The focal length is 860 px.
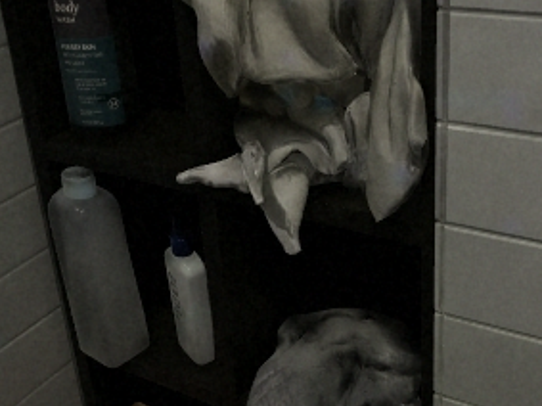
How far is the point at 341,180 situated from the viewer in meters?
0.69

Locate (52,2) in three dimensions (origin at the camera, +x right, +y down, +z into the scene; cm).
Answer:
(-20.0, -18.3, 78.0)

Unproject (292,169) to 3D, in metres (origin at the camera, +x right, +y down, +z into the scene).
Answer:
(0.016, -0.026, 0.663)

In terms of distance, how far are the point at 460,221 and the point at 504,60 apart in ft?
0.39

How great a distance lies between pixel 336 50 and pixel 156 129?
29.0cm

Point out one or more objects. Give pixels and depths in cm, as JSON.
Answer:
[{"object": "off-white cloth", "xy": [288, 46], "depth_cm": 60.3}, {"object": "dark toiletry container", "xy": [112, 79], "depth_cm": 80.4}, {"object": "pale bottle", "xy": [102, 255], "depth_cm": 84.7}]

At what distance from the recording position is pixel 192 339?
2.872 feet

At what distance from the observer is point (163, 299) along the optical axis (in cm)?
100.8

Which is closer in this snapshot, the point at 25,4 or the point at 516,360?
the point at 516,360

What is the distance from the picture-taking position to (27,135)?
2.783 ft

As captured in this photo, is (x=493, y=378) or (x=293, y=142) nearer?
(x=493, y=378)

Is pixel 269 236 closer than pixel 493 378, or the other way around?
pixel 493 378

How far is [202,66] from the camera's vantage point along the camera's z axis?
0.69 meters

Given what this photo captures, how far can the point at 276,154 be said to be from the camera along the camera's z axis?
0.66 metres

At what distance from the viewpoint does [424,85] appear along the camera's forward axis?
582 millimetres

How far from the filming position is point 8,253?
86.9 cm

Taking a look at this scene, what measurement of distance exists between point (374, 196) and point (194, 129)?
0.18 metres

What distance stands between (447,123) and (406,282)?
1.282ft
